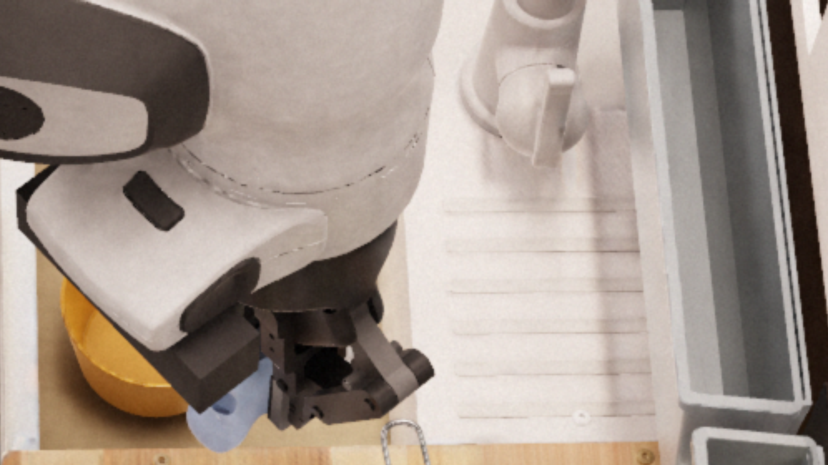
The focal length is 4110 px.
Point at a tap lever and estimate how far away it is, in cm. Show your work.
Location: (544, 112)
Edges: (542, 65), (542, 167)
Apparent size = 167 - 65 = 102 px
True size ≈ 4.0 cm
Depth = focal length * true size / apparent size = 4110 * 4.0 / 102 = 161.2 cm
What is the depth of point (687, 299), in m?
1.58
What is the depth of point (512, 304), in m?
1.63
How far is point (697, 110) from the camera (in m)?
1.61
